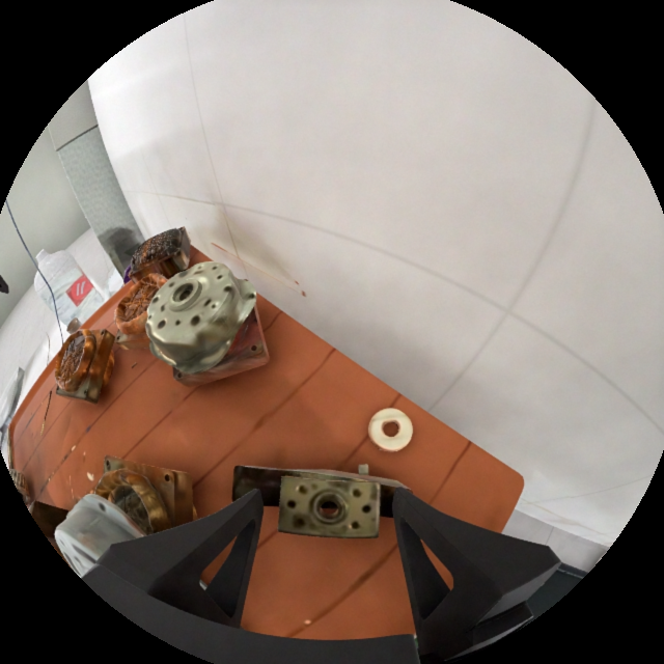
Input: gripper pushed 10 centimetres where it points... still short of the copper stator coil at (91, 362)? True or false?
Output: False
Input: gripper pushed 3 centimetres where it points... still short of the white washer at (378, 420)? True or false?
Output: True
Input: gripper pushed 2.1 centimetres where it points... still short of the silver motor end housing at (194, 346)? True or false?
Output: True
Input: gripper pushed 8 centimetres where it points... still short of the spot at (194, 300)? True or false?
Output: False
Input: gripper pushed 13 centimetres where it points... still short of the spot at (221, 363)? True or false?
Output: False
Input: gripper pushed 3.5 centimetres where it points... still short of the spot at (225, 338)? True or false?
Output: True
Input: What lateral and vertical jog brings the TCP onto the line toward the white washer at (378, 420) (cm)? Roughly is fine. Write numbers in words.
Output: Right three centimetres; up one centimetre
